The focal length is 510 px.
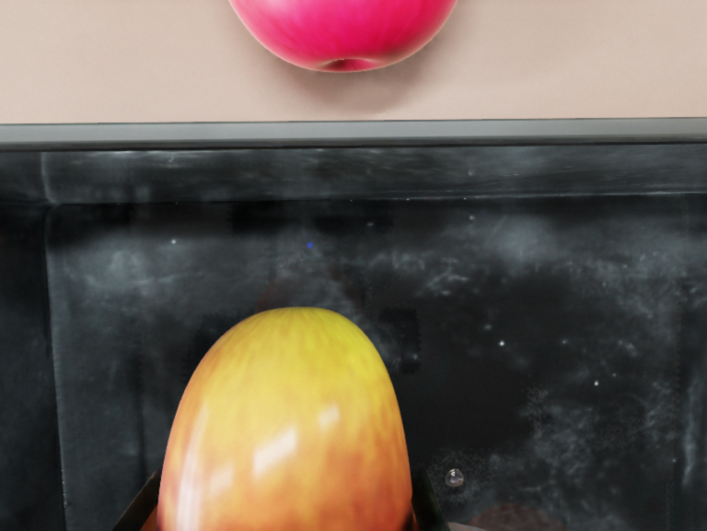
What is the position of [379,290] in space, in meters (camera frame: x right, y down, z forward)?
(0.010, 0.010, 0.195)

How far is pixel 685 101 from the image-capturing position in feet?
0.642

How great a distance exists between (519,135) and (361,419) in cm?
6.8

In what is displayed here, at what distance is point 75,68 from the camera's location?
185mm

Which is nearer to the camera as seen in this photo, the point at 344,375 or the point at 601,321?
the point at 344,375

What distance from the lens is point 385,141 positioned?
9.0 cm

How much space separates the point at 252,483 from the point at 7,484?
11.3 centimetres

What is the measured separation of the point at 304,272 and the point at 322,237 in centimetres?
1.5

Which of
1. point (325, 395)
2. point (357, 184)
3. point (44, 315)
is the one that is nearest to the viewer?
point (325, 395)

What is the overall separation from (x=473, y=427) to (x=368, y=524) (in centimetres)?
10.2

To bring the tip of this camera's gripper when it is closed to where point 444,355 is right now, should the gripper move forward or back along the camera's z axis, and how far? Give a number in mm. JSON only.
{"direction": "forward", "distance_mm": 46}

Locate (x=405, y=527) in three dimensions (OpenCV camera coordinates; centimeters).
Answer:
(1.2, 6.2, 12.1)

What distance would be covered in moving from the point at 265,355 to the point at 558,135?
0.074m

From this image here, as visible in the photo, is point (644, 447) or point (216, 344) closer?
point (216, 344)

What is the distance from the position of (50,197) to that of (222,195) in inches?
2.15

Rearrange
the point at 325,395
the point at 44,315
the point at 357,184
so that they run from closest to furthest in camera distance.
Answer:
the point at 325,395 < the point at 357,184 < the point at 44,315

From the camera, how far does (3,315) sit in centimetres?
16.5

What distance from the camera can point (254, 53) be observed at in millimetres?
187

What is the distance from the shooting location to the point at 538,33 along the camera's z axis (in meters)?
0.191

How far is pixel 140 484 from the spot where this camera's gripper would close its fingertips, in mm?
81

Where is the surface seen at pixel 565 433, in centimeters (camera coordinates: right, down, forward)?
(8.4, 6.7, 20.3)

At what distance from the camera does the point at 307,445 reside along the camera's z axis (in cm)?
10.7

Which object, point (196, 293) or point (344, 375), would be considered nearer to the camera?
point (344, 375)

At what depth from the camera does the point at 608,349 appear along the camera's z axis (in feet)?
0.659

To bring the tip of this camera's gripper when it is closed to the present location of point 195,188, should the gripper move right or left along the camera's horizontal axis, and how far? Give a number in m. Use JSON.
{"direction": "left", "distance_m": 0.030}

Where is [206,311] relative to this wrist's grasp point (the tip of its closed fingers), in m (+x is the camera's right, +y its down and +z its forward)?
(-0.039, -0.051, 0.040)

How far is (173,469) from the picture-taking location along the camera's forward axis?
11.3 centimetres
